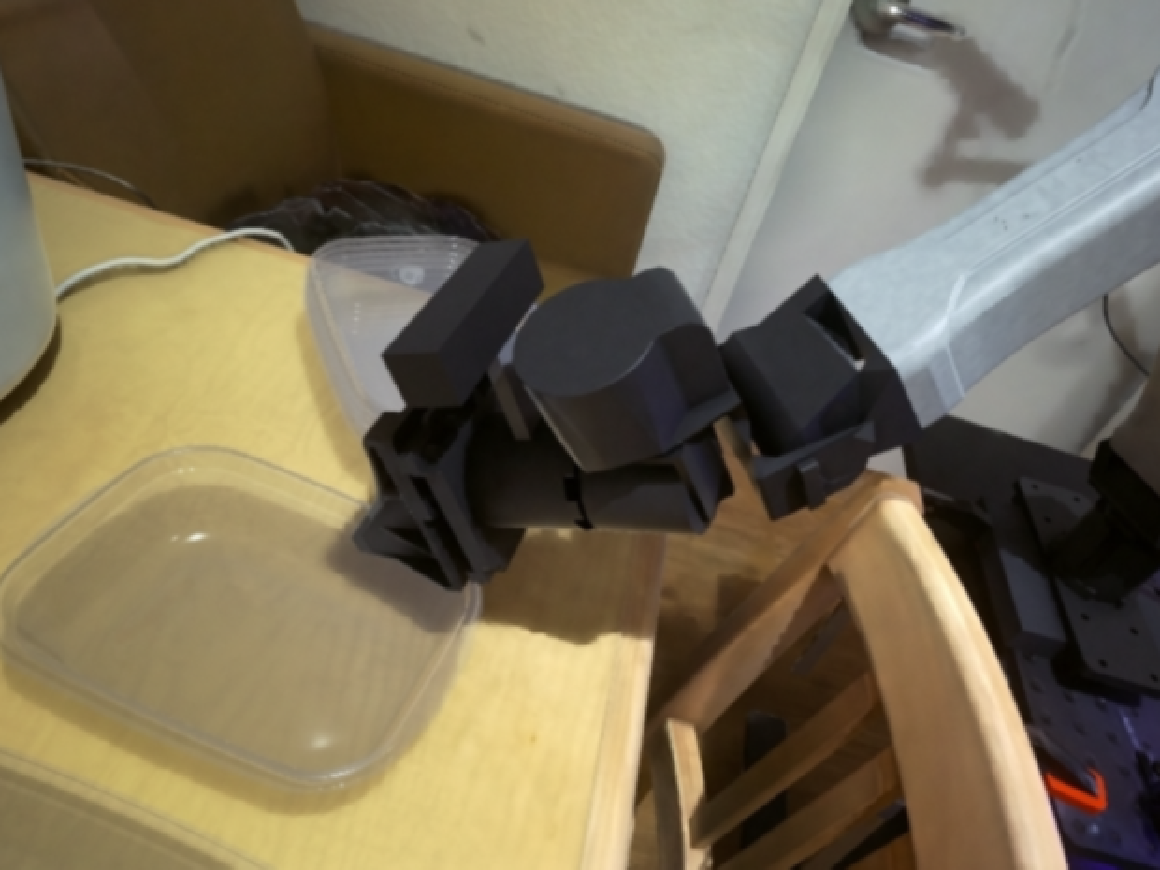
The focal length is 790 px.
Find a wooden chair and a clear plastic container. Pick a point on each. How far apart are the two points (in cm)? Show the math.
Wooden chair: at (921, 644), depth ≈ 42.9 cm
Clear plastic container: at (130, 646), depth ≈ 39.9 cm
Difference across the image ≈ 41.2 cm
Depth difference = 42.9 − 39.9 = 3.0 cm
Total distance = √(difference across the image² + depth difference²) = √(41.2² + 3.0²) = 41.3 cm
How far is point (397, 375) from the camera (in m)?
0.299
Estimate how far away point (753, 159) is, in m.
1.347
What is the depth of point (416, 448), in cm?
33.8
